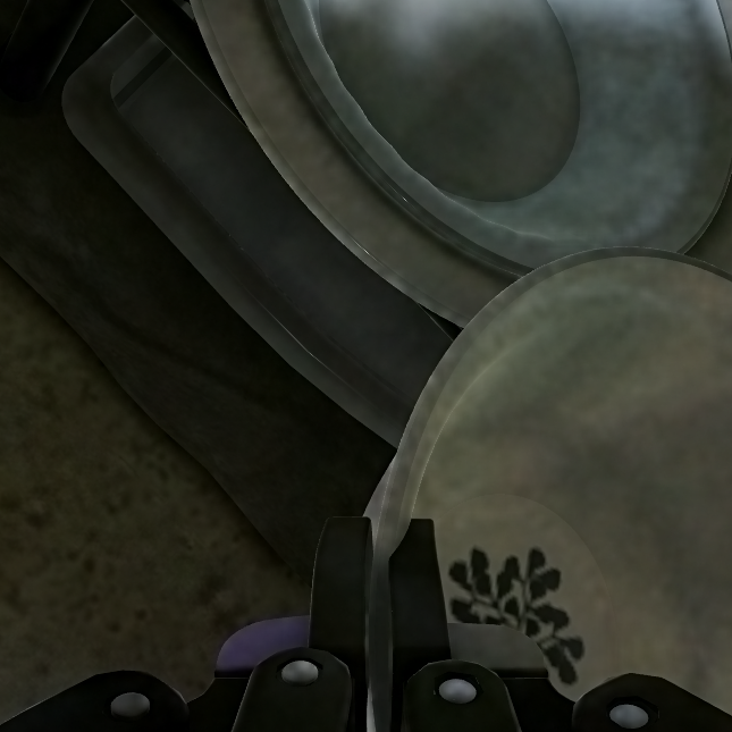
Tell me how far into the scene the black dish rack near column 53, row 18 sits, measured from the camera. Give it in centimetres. 26.3 centimetres
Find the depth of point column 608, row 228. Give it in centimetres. 29.3 centimetres
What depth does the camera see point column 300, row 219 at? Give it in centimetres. 31.1 centimetres
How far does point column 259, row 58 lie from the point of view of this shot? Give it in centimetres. 23.2 centimetres
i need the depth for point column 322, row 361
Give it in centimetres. 28.5 centimetres
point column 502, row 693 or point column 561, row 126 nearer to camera Point column 502, row 693
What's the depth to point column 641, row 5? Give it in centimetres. 33.5 centimetres
